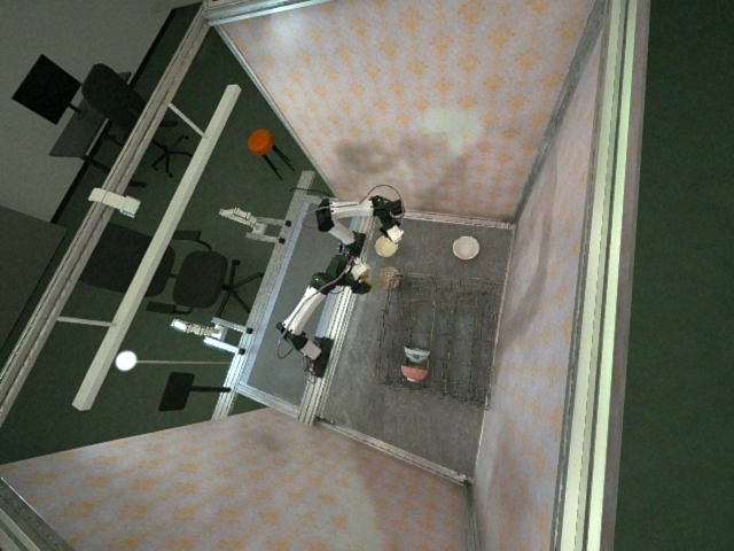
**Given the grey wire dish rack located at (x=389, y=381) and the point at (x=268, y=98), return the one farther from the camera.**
It's the grey wire dish rack located at (x=389, y=381).

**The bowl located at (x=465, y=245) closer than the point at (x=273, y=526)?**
no

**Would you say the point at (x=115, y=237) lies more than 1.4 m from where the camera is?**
yes

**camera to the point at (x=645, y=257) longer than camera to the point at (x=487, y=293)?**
yes

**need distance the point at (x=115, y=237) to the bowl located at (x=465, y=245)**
approx 2.33 m

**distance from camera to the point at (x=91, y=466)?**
Maybe 0.67 m.

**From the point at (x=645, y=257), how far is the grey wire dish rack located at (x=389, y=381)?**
Roughly 1.89 m in a straight line.

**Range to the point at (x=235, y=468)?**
It's roughly 0.83 m from the lens.

